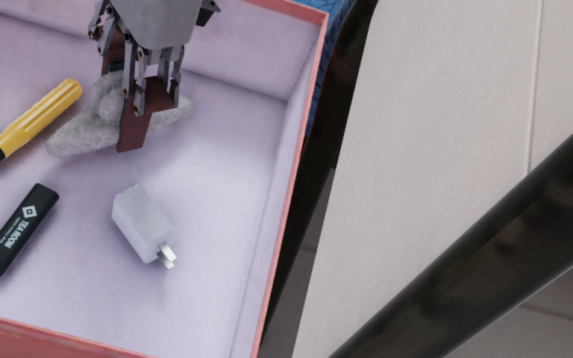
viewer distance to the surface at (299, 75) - 0.77m
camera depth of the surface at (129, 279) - 0.68m
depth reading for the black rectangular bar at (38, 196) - 0.68m
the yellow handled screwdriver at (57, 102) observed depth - 0.72m
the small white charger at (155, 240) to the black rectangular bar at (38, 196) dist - 0.10m
